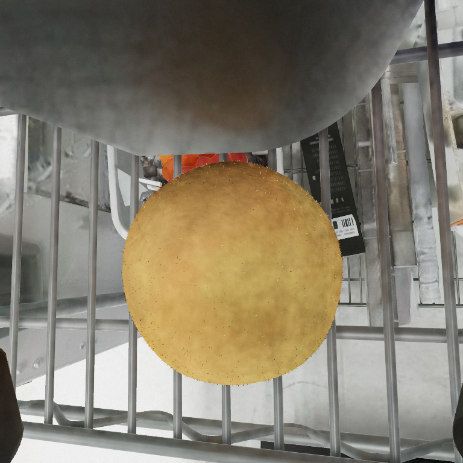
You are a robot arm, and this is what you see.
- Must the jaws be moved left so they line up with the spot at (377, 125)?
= No
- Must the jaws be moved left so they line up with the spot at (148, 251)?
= Yes
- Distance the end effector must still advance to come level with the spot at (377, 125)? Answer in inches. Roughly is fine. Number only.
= 3
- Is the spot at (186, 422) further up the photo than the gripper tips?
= No
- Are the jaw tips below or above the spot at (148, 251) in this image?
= Below
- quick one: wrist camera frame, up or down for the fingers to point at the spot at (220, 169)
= up
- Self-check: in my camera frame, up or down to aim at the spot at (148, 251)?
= up
